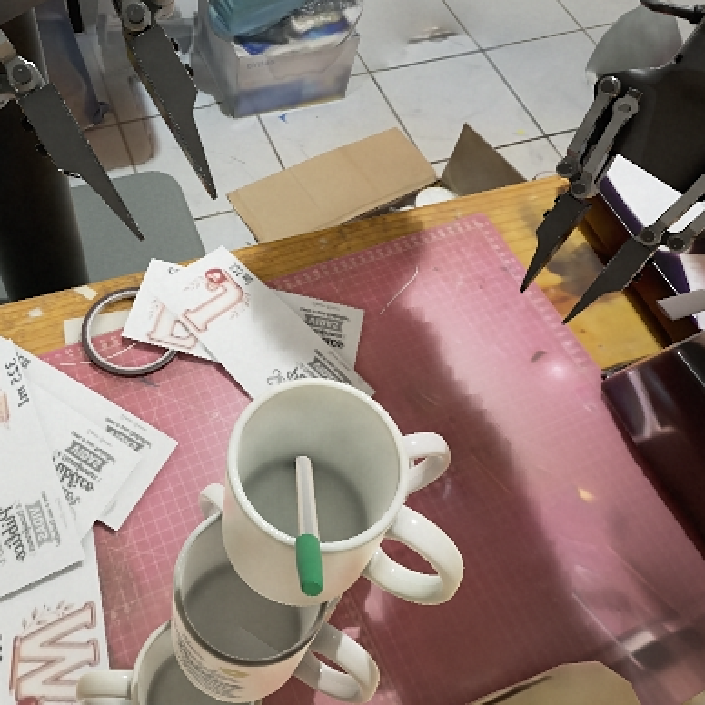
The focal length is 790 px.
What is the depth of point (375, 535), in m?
0.34
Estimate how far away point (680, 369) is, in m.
0.63
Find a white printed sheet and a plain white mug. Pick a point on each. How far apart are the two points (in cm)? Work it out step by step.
White printed sheet: pixel (26, 516), depth ≈ 61.3 cm
Plain white mug: pixel (378, 467), depth ≈ 39.5 cm
Difference across the image ≈ 25.8 cm
Depth difference = 61.3 − 39.5 = 21.8 cm
Total distance = √(difference across the image² + depth difference²) = √(25.8² + 21.8²) = 33.8 cm
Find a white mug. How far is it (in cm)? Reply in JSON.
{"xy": [266, 649], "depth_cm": 48.2}
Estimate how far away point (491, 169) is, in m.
1.41
